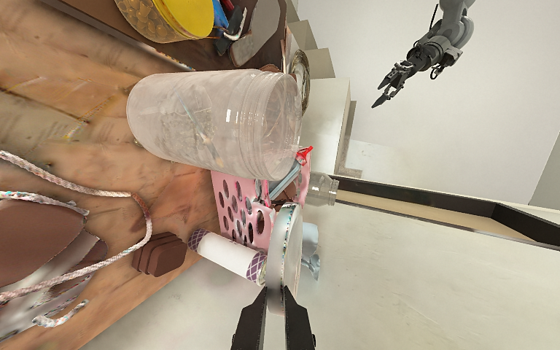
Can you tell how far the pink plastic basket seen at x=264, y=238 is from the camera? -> 31.5 centimeters.
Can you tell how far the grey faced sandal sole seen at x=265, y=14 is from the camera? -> 35.5 centimeters.
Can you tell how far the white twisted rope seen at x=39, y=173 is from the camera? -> 15.0 centimeters.
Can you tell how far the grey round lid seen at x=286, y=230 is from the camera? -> 13.9 centimeters.
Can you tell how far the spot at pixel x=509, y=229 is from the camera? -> 99.5 centimeters.
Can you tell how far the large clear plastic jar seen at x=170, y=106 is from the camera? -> 16.9 centimeters.
